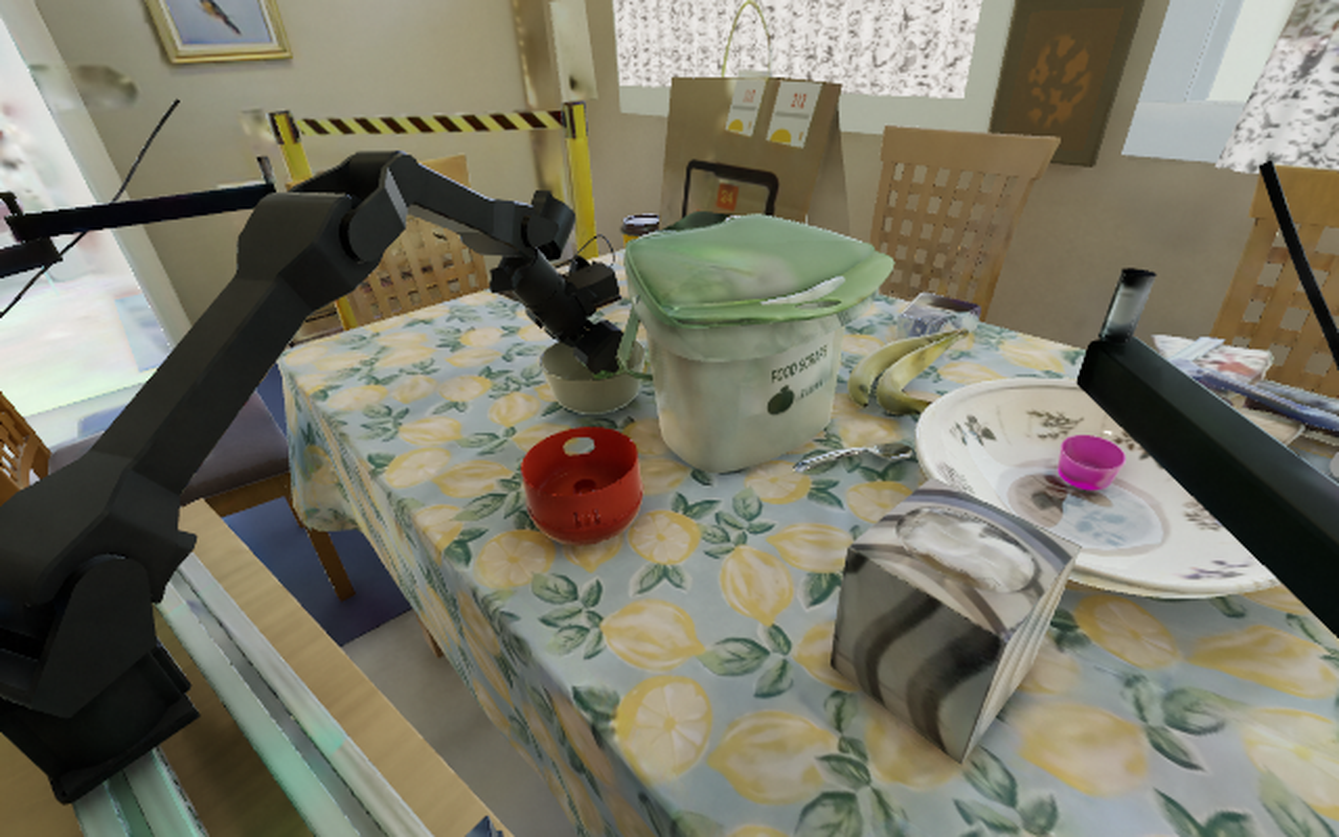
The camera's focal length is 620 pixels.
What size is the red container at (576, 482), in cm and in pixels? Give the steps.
Physical size ~ 11.4 cm
Opposite edges: (525, 496), (639, 476)
Size in pixels = sqrt((639 - 525)**2 + (496 - 476)**2) = 116 px
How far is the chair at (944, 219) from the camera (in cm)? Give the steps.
Physical size ~ 36.2 cm
Opposite edges: (874, 210), (1016, 229)
Size in pixels = sqrt((1016 - 874)**2 + (229 - 210)**2) = 143 px
Distance = focal length * physical size / size in pixels = 620 * 36.2 / 143 = 157.0 cm
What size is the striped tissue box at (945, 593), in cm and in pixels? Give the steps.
Physical size ~ 17.0 cm
Opposite edges: (891, 712), (988, 502)
Size in pixels = sqrt((988 - 891)**2 + (712 - 502)**2) = 231 px
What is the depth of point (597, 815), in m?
0.552
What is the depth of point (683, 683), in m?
0.492
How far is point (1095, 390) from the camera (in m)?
0.277
